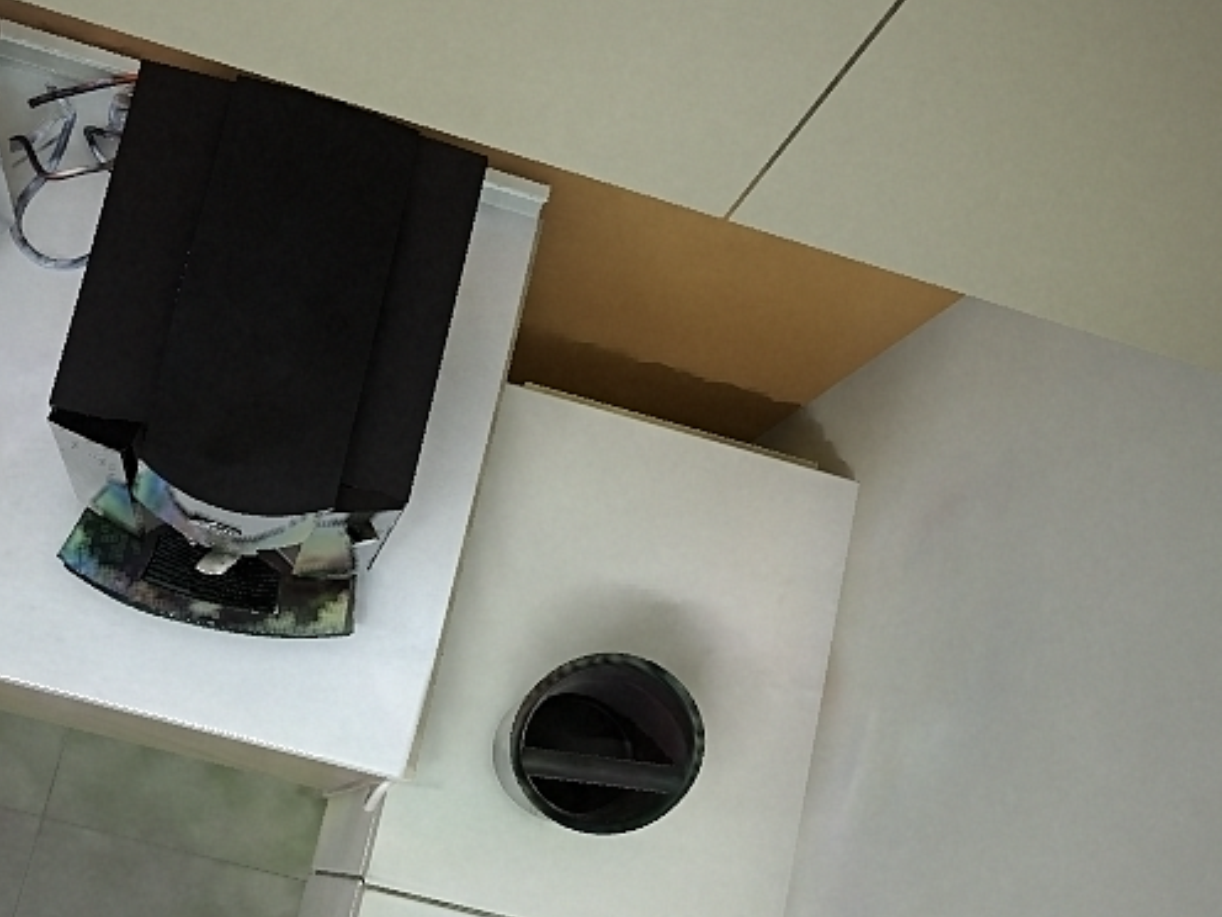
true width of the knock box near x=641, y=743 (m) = 0.2
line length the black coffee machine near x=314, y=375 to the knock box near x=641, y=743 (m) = 0.6
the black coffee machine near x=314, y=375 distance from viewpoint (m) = 1.2
